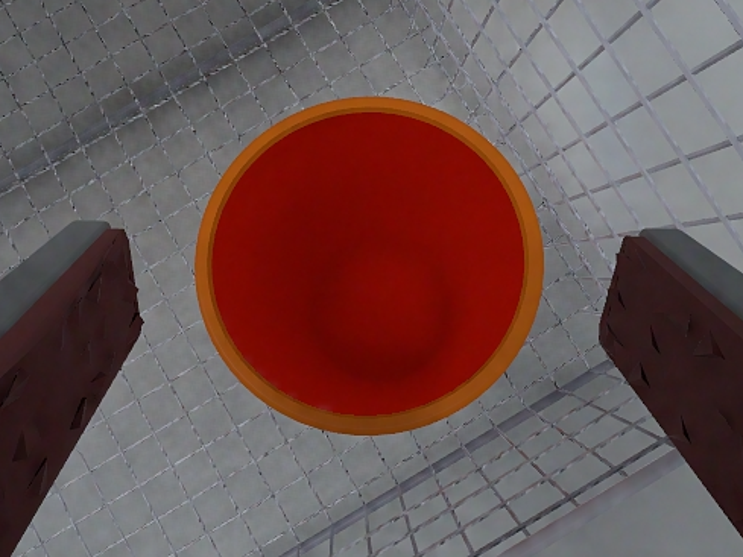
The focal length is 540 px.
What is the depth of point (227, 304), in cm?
12.1
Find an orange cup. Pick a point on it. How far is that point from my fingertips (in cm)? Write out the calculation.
Where the fingertips would meet: at (368, 284), depth ≈ 7.4 cm
Orange cup: at (365, 199), depth ≈ 16.4 cm
Forward = object depth - fingertip depth = 16.4 - 7.4 = 9.0 cm
Right of the fingertips ≈ 0.6 cm
Down from the fingertips ≈ -1.7 cm
Straight-line distance = sqrt(forward^2 + right^2 + down^2) = sqrt(9.0^2 + 0.6^2 + (-1.7)^2) = 9.2 cm
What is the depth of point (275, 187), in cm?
13.6
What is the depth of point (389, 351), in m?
0.182
